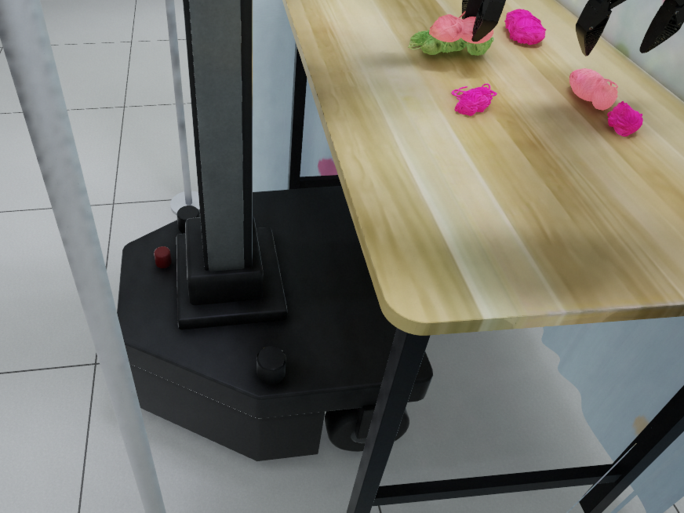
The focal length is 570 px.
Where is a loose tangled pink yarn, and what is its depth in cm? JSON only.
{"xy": [481, 101], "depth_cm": 88.5}
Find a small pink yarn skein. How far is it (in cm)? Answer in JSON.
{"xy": [622, 114], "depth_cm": 84.6}
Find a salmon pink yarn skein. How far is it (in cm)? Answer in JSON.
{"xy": [445, 25], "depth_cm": 95.3}
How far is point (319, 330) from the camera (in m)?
1.130
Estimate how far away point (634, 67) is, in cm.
102.2
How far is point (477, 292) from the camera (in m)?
0.620
